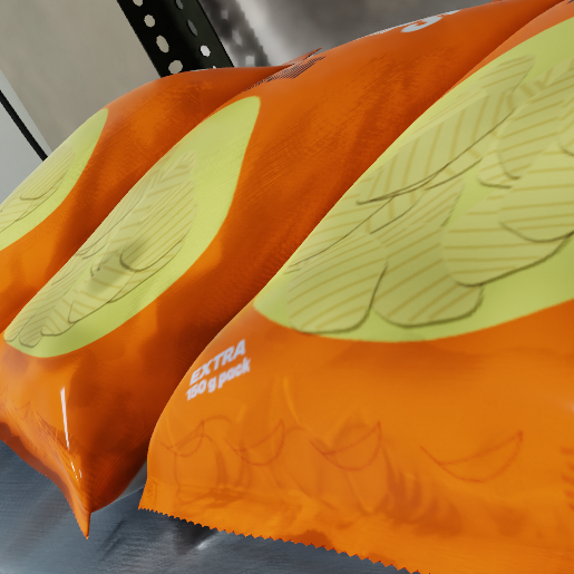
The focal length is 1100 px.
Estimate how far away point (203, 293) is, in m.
0.374
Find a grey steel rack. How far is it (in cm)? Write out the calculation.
Position in the image: (159, 10)
Edge pixels: (139, 40), (200, 5)
Size in pixels = √((200 − 139)² + (40 − 5)²) = 70 px
True size ≈ 5.3 cm
Distance = focal length × true size / size in pixels = 1100 × 5.3 / 70 = 83.3 cm
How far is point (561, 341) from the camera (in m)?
0.199
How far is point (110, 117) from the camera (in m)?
0.576
